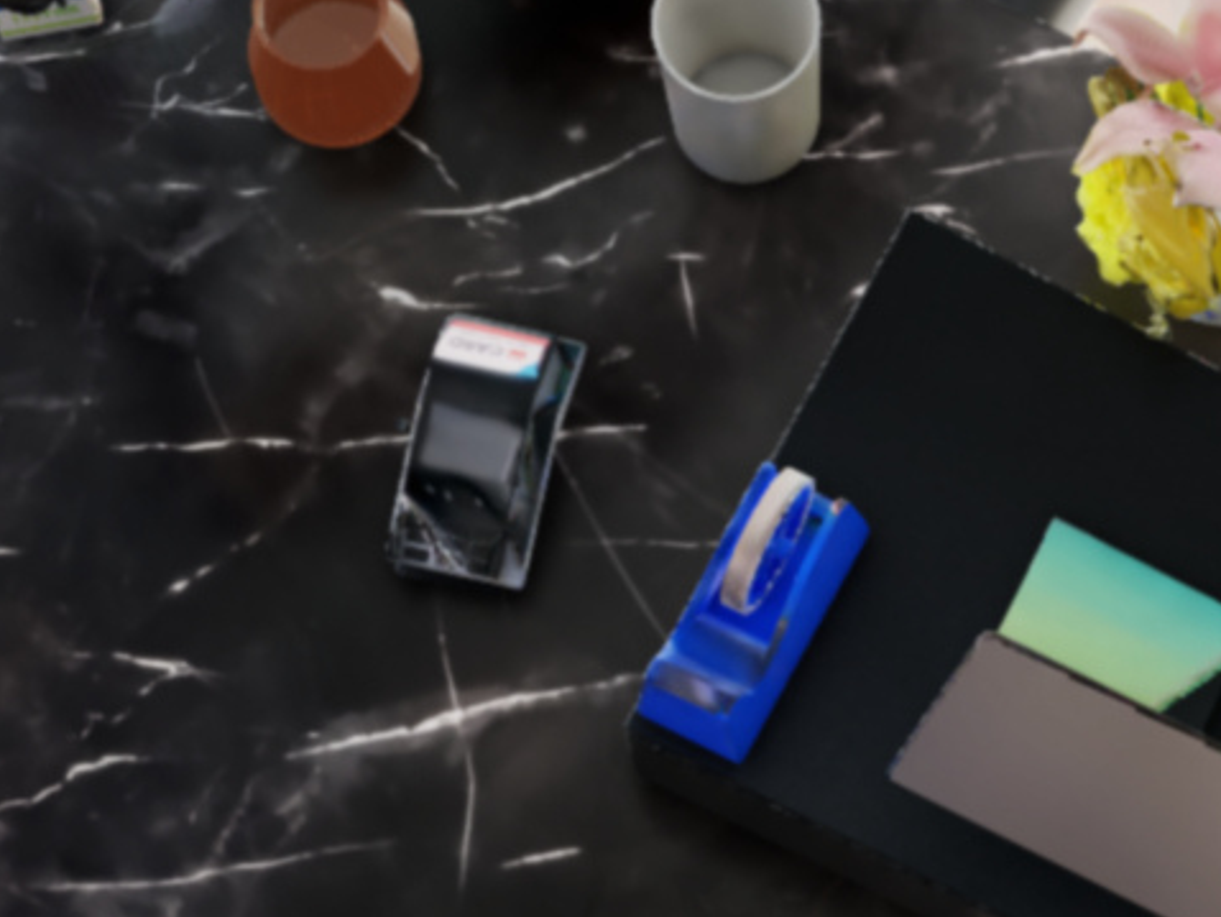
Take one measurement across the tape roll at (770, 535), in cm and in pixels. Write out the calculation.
Real size ~ 8.6 cm
Opposite edges: (733, 608), (801, 472)
Size in the image = sqrt((801 - 733)**2 + (608 - 472)**2) = 152 px
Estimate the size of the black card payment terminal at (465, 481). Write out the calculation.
Real size ~ 15.9 cm
Opposite edges: (438, 584), (508, 324)
Size in the image = sqrt((508 - 438)**2 + (584 - 324)**2) = 269 px
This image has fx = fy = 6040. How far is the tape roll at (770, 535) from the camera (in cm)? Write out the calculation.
Depth = focal length * real size / size in the image = 6040 * 8.6 / 152 = 341.7 cm
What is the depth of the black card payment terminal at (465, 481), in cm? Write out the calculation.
Depth = focal length * real size / size in the image = 6040 * 15.9 / 269 = 357.0 cm
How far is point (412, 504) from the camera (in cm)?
355.2
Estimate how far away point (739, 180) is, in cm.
364.6
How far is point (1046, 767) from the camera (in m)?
3.31
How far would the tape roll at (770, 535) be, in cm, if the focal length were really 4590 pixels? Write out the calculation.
Depth = focal length * real size / size in the image = 4590 * 8.6 / 152 = 259.7 cm
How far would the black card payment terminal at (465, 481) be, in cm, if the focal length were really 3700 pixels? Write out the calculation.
Depth = focal length * real size / size in the image = 3700 * 15.9 / 269 = 218.7 cm
